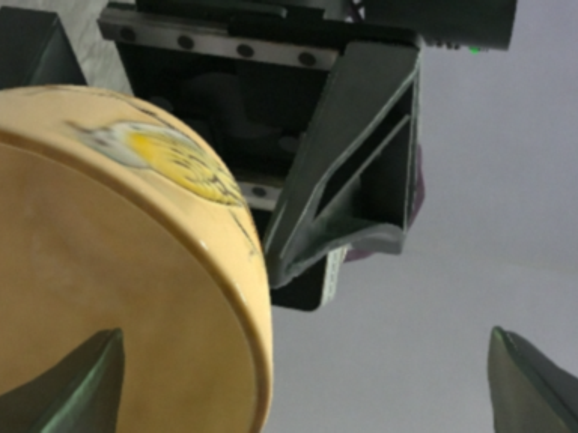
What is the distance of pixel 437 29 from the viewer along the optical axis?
0.346m

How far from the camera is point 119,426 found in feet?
0.799

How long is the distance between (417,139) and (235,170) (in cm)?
8.3

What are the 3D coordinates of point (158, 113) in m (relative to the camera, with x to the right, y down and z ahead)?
(-0.030, -0.024, 0.210)

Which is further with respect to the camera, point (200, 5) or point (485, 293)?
point (485, 293)

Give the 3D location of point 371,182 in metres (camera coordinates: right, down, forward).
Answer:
(0.028, -0.012, 0.311)

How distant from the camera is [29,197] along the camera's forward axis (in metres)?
0.253

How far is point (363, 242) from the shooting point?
0.332 meters

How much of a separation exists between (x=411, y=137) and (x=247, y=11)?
65mm

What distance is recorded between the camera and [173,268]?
25.7 cm

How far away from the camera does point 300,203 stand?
0.234m

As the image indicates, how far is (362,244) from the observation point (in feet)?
1.097

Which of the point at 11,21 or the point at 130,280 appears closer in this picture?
the point at 130,280

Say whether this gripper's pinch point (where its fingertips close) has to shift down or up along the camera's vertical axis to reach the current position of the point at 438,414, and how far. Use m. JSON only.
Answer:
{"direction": "down", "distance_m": 0.128}

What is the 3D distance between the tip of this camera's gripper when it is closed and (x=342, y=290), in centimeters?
70.9

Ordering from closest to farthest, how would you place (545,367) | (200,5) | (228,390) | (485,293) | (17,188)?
(545,367) → (228,390) → (17,188) → (200,5) → (485,293)

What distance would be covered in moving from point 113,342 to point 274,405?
611 millimetres

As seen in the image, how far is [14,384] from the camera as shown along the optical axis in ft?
0.816

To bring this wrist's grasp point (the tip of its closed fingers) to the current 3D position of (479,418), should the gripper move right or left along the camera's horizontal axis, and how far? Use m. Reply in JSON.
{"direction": "right", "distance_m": 0.159}

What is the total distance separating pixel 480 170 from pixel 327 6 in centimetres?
57.9

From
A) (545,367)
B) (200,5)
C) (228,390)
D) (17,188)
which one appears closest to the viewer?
(545,367)

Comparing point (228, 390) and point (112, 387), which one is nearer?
point (112, 387)

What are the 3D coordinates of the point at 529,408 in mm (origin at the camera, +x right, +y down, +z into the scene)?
(45, 36, 169)

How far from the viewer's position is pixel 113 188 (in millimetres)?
171

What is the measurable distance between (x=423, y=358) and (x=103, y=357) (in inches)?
26.42

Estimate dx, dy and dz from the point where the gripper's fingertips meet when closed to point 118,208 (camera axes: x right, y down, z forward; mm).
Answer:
(-51, -45, 52)

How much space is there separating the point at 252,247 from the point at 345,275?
0.731 metres
